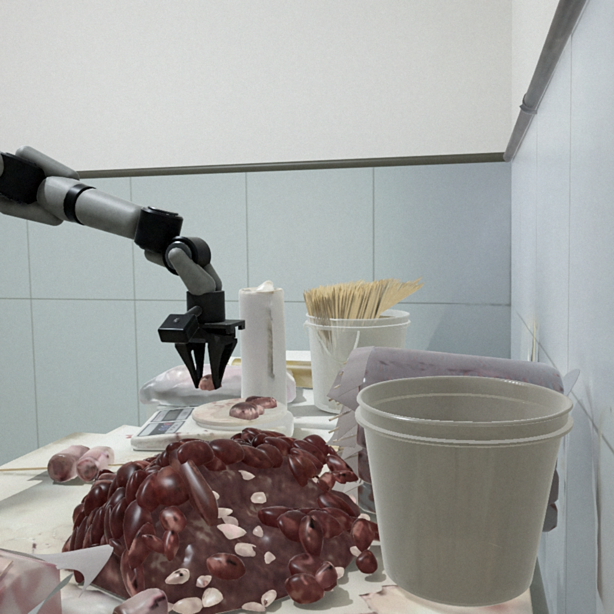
How far is the plastic tub at (448, 533) from where the picture was taken?
=> 20.1 inches
Checking: how far is the meat skewer at (83, 463) from my camera right now?
=> 32.1 inches
How far off is the spot at pixel (223, 435) from whoever took this picture?
=> 36.8 inches
Does the gap between the lens and the spot at pixel (84, 199) exceed 18 inches? Return a boolean.
=> true
how far apart the plastic tub at (448, 533) and the meat skewer at (83, 463)
=> 19.5 inches
i need the depth for the spot at pixel (47, 217)
=> 41.6 inches
please estimate depth for the spot at pixel (240, 378)
=> 47.2 inches
